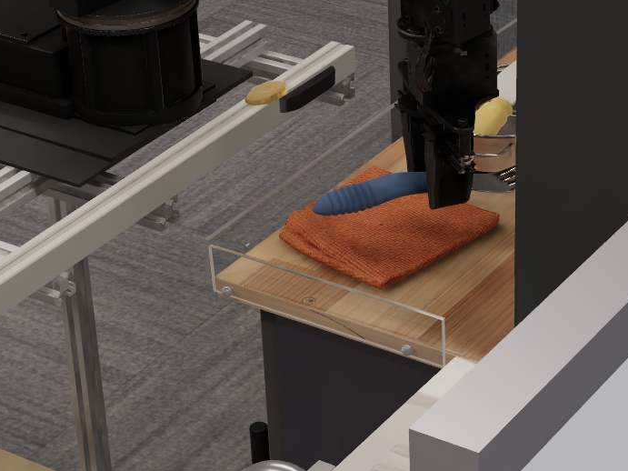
**Report the point-to-point distance between point [261, 139] and point [180, 346].
A) 0.72 m
B) 1.05 m
C) 0.50 m**
C) 0.50 m

**How far away from the viewer does point [180, 346] sit?
A) 0.72 m
B) 1.27 m
C) 2.23 m**
C) 2.23 m

**Which is the more faraway one, point [261, 139] or the fork @ [349, 199]?
A) point [261, 139]
B) the fork @ [349, 199]**
A) point [261, 139]

**Estimate the camera's range to point [116, 377].
A) 2.18 m
B) 1.22 m**
A) 2.18 m

**For this photo, is point [25, 378] or point [486, 66] closer to the camera?
A) point [25, 378]
B) point [486, 66]**
B) point [486, 66]

**For this image, is point [33, 224] less than 1 m away from the camera?
A) Yes
B) No**
B) No

**What is the distance between the camera and point [432, 193]?
A) 1.18 m
B) 0.58 m
C) 0.29 m**
A) 1.18 m

**Between the fork @ [349, 199] and point [486, 66], what's the distance?
A) 0.11 m
B) 0.07 m**
A) 0.11 m

